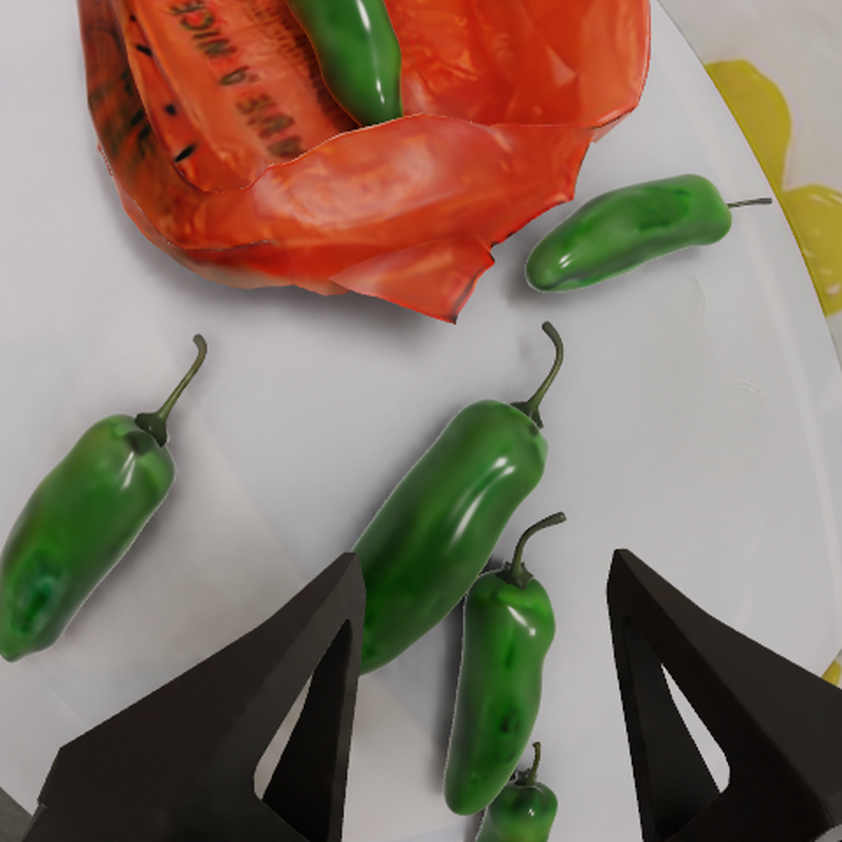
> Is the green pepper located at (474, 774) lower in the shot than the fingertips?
Yes.
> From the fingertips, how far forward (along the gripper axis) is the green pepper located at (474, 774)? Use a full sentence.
Depth-wise, along the approach, the green pepper located at (474, 774) lies in front of the fingers by 0.6 cm.
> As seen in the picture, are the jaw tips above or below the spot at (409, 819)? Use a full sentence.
The jaw tips appear above the spot at (409, 819) in the picture.
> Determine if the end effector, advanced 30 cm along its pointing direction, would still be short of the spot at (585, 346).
no
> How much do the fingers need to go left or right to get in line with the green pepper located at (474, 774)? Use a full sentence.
The off-center distance of the green pepper located at (474, 774) from the gripper centerline is 0.7 cm left.
